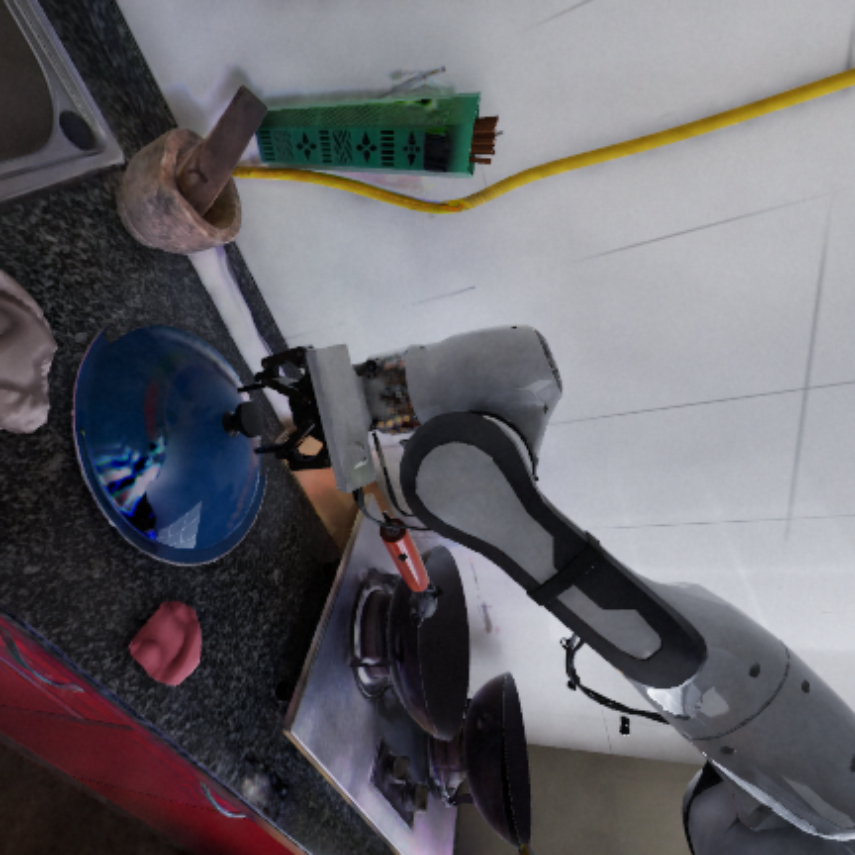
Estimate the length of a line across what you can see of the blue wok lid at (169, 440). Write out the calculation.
Real span ≈ 29.0 cm
Edge pixels: (169, 327), (169, 564)
Apparent span = 564 - 327 = 237 px
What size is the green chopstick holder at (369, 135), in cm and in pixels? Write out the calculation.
Real span ≈ 27.3 cm
Edge pixels: (259, 149), (496, 133)
Apparent span = sqrt((496 - 259)^2 + (149 - 133)^2) = 238 px
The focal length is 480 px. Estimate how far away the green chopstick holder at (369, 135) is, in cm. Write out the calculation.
Distance = focal length * real span / apparent span = 480 * 27.3 / 238 = 55.1 cm
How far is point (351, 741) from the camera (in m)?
0.70
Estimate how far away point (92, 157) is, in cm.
54.6
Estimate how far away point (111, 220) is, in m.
0.57
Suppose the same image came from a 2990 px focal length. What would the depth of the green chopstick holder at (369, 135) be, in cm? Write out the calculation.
Distance = focal length * real span / apparent span = 2990 * 27.3 / 238 = 343.0 cm
